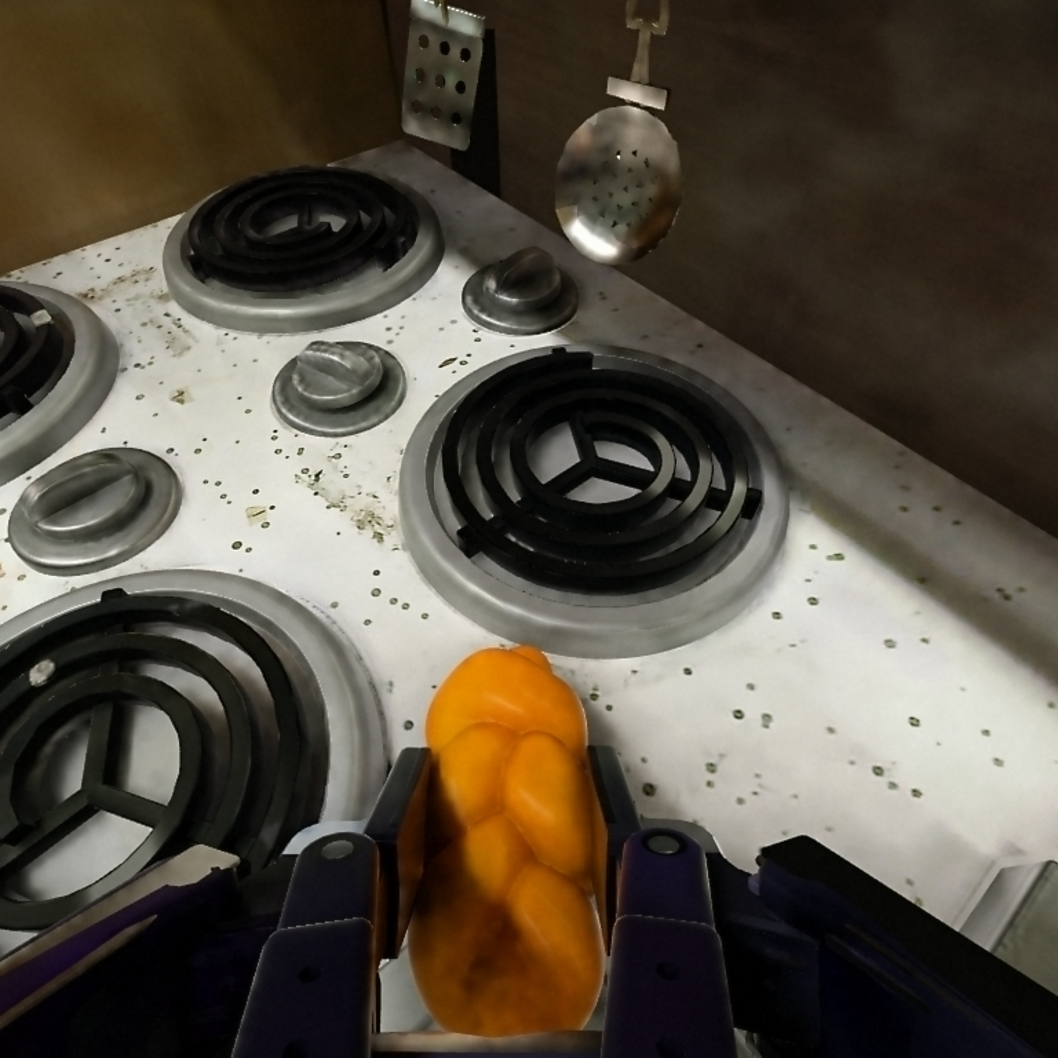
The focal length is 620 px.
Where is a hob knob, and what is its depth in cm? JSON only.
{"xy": [75, 495], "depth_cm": 20.3}
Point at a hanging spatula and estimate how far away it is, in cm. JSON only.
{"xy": [460, 32], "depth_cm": 22.2}
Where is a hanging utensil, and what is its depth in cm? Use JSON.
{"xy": [627, 248], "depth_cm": 20.2}
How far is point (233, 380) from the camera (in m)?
0.256
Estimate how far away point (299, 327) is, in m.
0.273
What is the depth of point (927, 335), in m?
0.206
